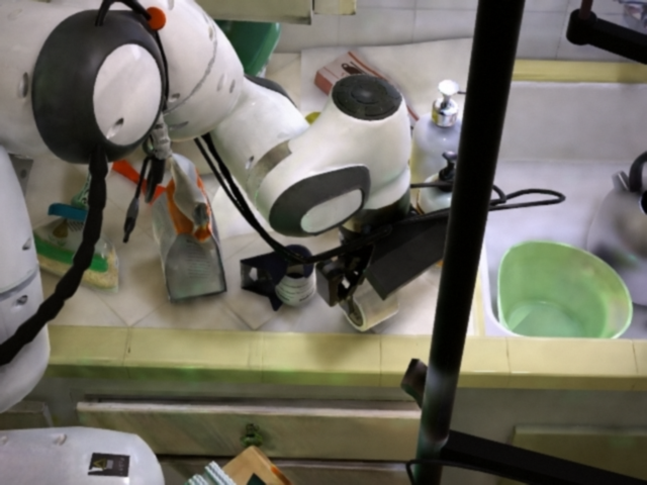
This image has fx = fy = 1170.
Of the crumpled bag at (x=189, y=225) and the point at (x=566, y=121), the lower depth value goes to the crumpled bag at (x=189, y=225).
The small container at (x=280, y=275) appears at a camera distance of 1.4 m.
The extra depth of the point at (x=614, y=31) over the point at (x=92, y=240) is 0.4 m.
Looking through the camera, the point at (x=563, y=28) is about 1.7 m away.
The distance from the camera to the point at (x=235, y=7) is 1.3 m.
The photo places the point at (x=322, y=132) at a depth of 1.1 m.
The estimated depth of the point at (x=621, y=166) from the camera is 1.9 m.
